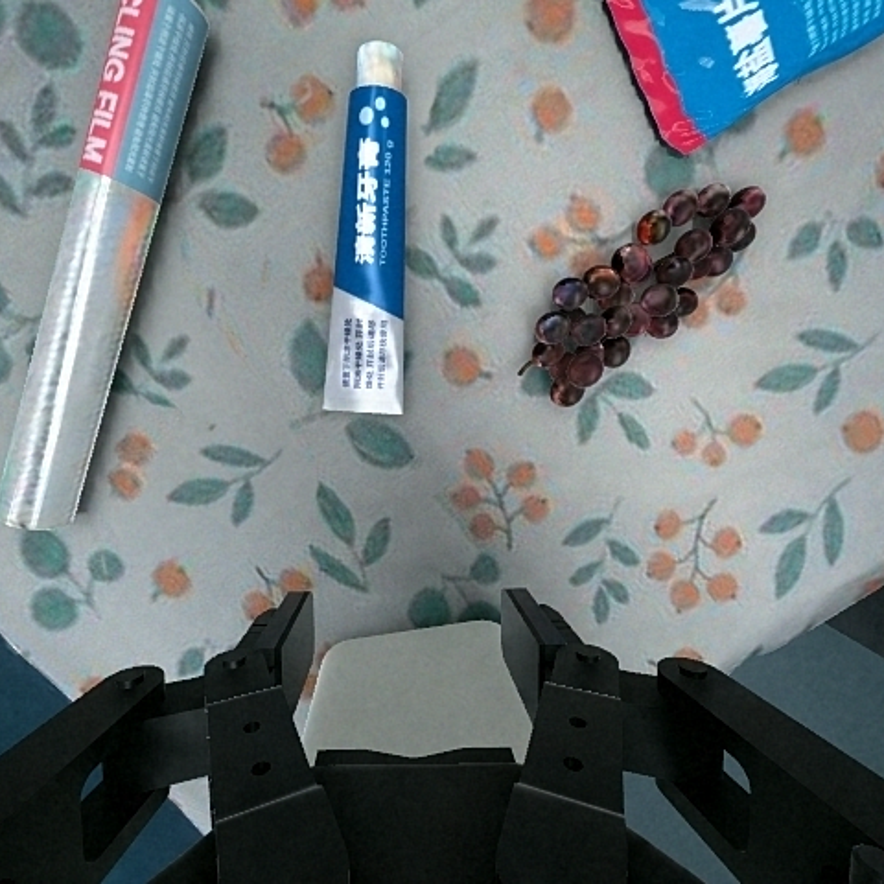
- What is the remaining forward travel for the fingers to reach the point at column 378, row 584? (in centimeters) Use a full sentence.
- Along the gripper's pointing direction, the point at column 378, row 584 lies ahead of the fingertips by 17.3 cm.
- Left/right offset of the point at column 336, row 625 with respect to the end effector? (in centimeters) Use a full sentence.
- The lateral offset of the point at column 336, row 625 from the gripper fingertips is 4.6 cm left.
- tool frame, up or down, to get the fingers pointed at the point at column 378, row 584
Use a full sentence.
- In the gripper's own frame, the vertical direction toward the point at column 378, row 584 is down.
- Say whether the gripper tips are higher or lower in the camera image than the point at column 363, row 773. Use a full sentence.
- The gripper tips are higher in the camera image.
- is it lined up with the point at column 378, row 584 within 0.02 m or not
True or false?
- False.
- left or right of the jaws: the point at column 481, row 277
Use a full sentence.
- The point at column 481, row 277 is positioned to the gripper's right.
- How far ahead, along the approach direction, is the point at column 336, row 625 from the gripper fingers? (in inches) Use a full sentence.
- The axial distance from the jaws to the point at column 336, row 625 is 6.9 in.
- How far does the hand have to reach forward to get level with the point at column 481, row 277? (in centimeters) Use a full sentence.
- The point at column 481, row 277 lies ahead of the gripper tips, along the gripper axis, by 15.7 cm.
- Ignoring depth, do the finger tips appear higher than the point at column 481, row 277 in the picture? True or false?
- False.
